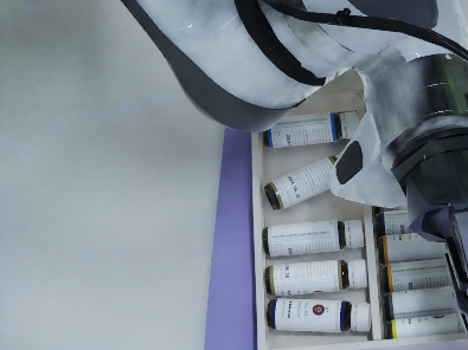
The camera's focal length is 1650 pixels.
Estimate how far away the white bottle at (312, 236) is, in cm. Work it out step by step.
Physical span ≈ 6.4 cm
Edges: (263, 241), (344, 234)
Span in the image = √((344 − 263)² + (241 − 234)²) = 81 px
Depth = focal length × physical span ÷ span in the image = 1650 × 6.4 ÷ 81 = 130.4 cm
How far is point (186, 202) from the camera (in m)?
1.35
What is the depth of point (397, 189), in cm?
120.6
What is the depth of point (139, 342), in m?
1.28
